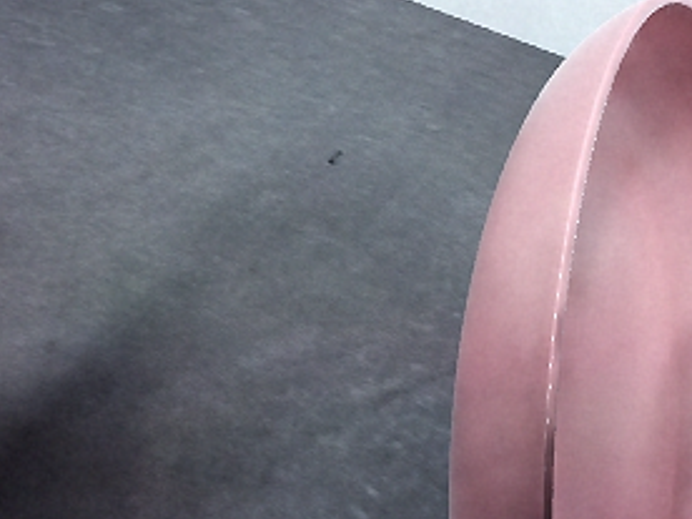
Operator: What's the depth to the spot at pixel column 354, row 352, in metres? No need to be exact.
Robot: That's 0.32 m.
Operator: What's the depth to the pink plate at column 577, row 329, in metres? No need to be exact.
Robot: That's 0.18 m.
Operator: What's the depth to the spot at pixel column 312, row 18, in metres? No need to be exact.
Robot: That's 0.59 m.
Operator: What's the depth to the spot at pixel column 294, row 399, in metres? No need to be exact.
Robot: That's 0.30 m.
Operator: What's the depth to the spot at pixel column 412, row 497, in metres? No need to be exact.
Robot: That's 0.27 m.
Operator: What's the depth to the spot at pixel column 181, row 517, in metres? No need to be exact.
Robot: That's 0.26 m.
